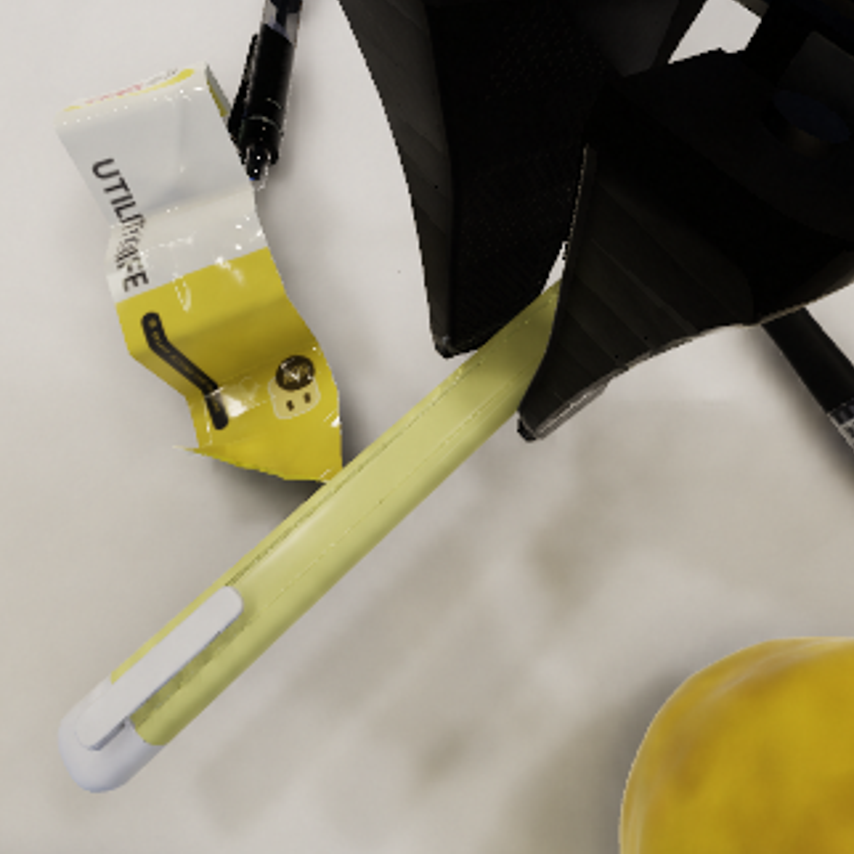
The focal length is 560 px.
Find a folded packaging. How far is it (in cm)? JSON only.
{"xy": [197, 245], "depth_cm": 13.2}
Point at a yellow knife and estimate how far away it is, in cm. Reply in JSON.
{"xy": [202, 629], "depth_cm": 8.9}
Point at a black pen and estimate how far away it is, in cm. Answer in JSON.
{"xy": [269, 59], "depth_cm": 17.0}
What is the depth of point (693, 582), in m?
0.131
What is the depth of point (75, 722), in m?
0.086
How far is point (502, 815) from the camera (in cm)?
11.8
